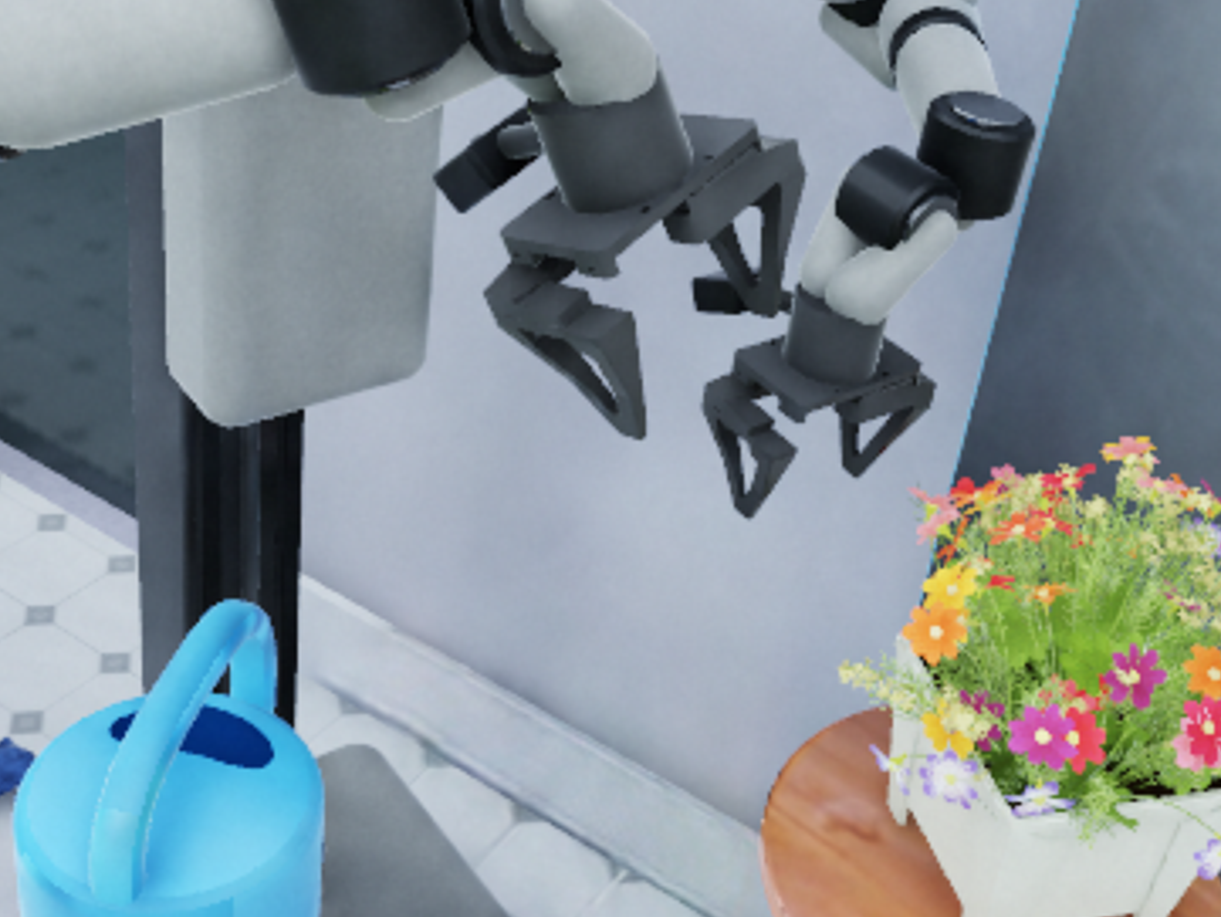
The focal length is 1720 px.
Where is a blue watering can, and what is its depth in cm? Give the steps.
Location: (184, 898)
Edge pixels: (13, 818), (323, 818)
Apparent size = 323 - 13 = 310 px
Physical size ≈ 13.0 cm
Depth = focal length × physical size / apparent size = 1720 × 13.0 / 310 = 72.1 cm
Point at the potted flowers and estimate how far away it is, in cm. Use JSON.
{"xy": [1026, 746], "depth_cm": 88.9}
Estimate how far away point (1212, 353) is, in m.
1.138
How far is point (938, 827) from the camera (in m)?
1.062
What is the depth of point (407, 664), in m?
2.050
